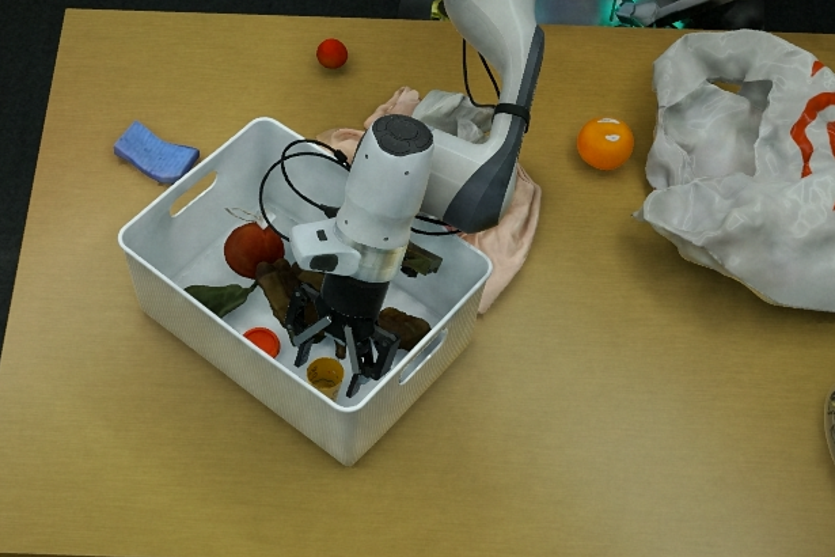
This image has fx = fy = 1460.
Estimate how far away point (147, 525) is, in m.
1.714
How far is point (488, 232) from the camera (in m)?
1.958
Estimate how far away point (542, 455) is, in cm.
177.9
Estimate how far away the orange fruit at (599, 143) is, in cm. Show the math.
Actual size ≈ 7.7 cm
Edge pixels: (577, 143), (633, 143)
Size in pixels = 633 − 577 = 56 px
Distance = focal length × actual size ÷ size in pixels = 1460 × 7.7 ÷ 56 = 200.8 cm
